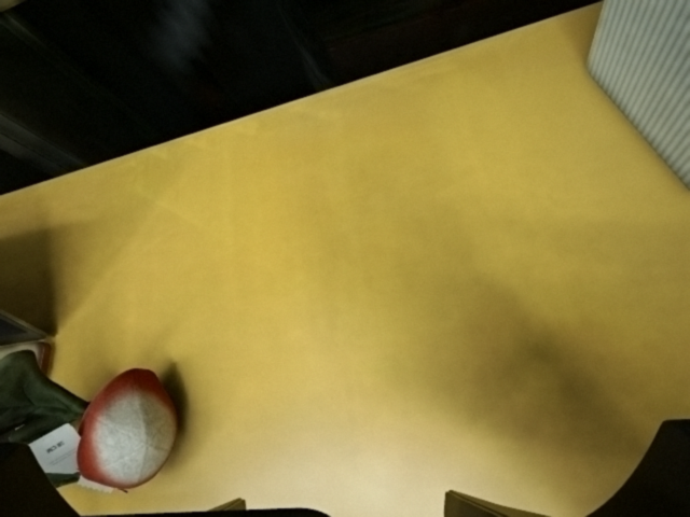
Q: Depth-wise, which is further back, the red plush vegetable seen at column 121, row 421 or pixel column 169, row 186?
A: Pixel column 169, row 186
Q: Please tell me the depth of pixel column 85, row 365 as seen from the camera.
A: 411 mm
Q: What's the distance to pixel column 613, row 237 from the camera position?
A: 304 mm
Q: What depth does the camera see pixel column 494, row 464 at?
A: 279 mm
Q: dist the red plush vegetable seen at column 121, row 421 to pixel column 85, row 365?
A: 152 mm
Q: How far is pixel column 494, row 464 away from pixel column 686, row 148?
A: 267 mm
